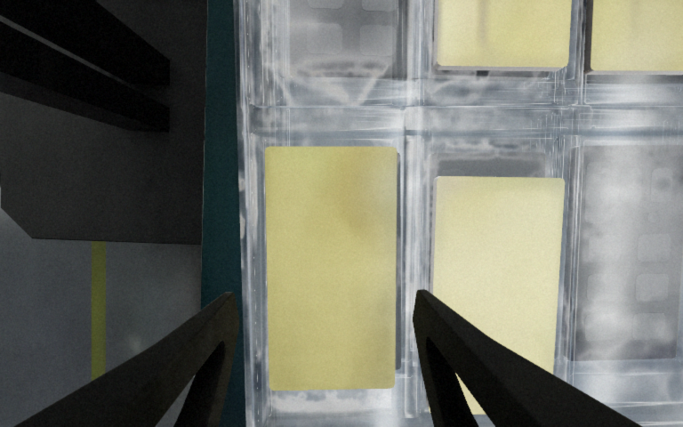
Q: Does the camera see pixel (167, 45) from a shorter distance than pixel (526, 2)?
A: no
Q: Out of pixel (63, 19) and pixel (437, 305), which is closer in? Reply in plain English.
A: Measured from the camera, the closer of pixel (63, 19) and pixel (437, 305) is pixel (437, 305).
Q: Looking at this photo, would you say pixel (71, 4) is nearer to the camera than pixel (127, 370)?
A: no
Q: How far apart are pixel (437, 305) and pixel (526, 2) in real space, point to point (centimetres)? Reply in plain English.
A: A straight line from pixel (437, 305) to pixel (526, 2) would be 12.6 cm long.
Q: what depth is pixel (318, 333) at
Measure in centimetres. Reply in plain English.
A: Measured from the camera, pixel (318, 333) is 13.6 cm away.
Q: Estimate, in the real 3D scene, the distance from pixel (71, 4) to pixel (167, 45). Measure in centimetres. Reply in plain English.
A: Pixel (167, 45) lies at a distance from pixel (71, 4) of about 25.2 cm.
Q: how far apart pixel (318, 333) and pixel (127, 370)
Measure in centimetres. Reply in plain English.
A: distance from pixel (318, 333) to pixel (127, 370) is roughly 8.4 cm
